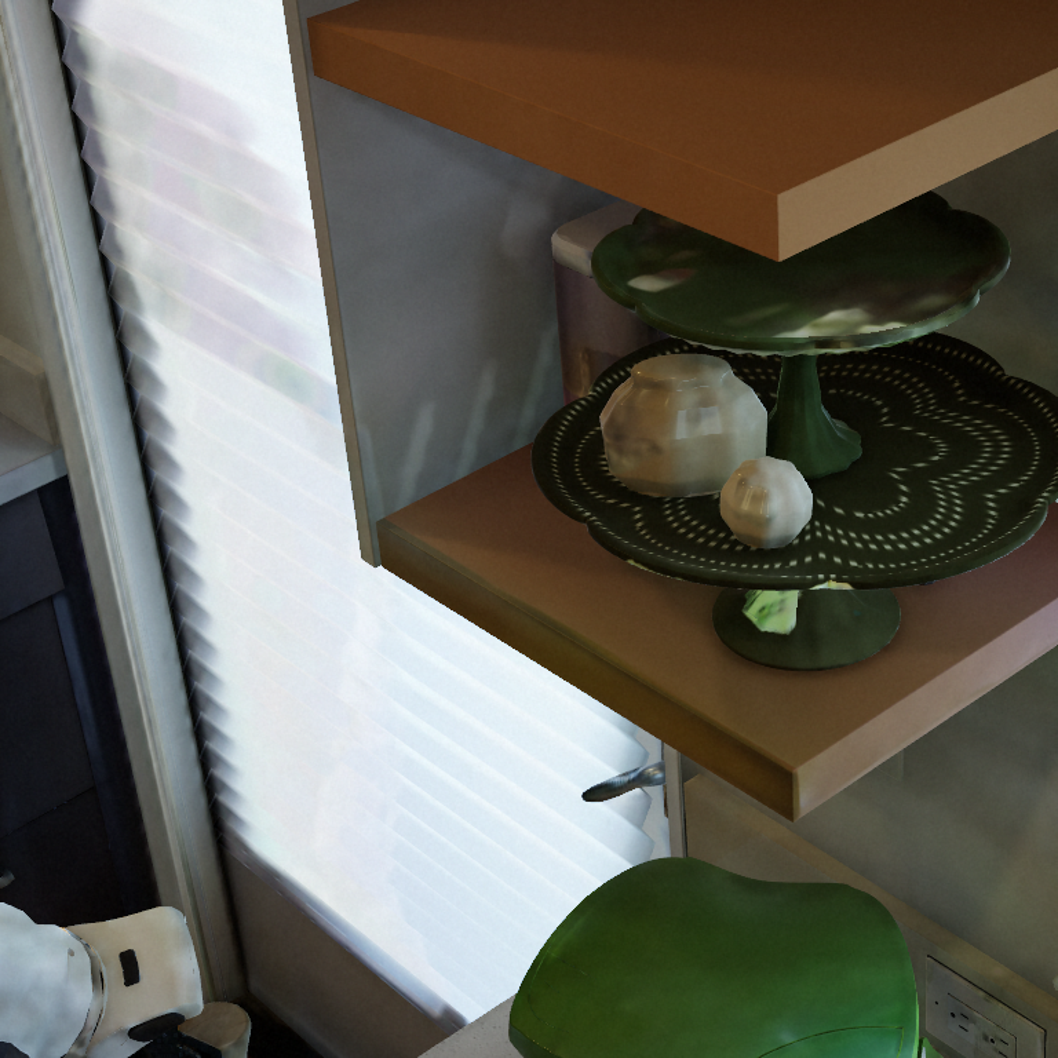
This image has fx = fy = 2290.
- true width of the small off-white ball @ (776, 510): 0.05 metres
